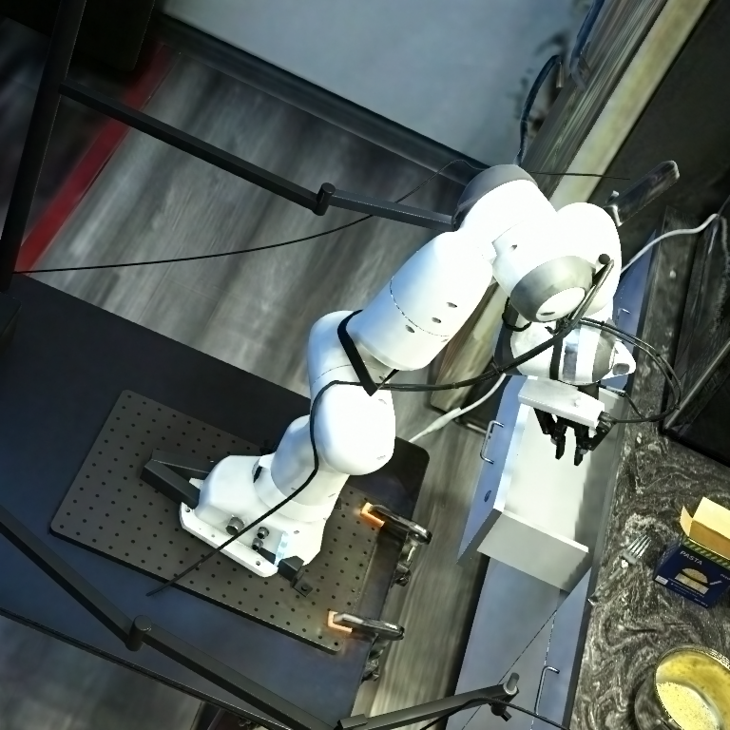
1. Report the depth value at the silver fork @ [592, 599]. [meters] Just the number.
2.48
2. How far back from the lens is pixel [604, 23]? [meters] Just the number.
3.88
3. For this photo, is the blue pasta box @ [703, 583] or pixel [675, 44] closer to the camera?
blue pasta box @ [703, 583]
